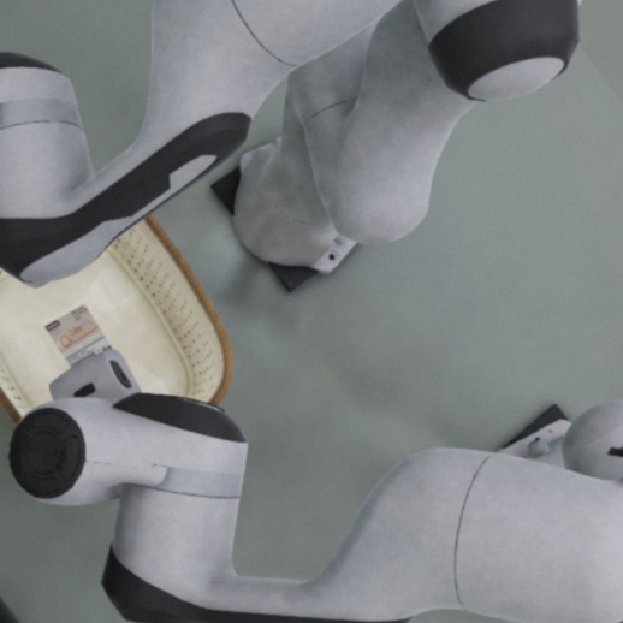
From the lens, point 302,500 is about 4.3 feet away.
From the lens, point 194,265 is about 4.4 feet away.
From the lens, point 337,405 is about 4.4 feet away.
From the lens, point 71,345 is about 4.0 feet away.
From the lens, point 229,263 is about 4.4 feet away.
From the lens, point 339,39 is about 2.3 feet away.
Point 143,367 lies at roughly 4.0 feet from the camera.
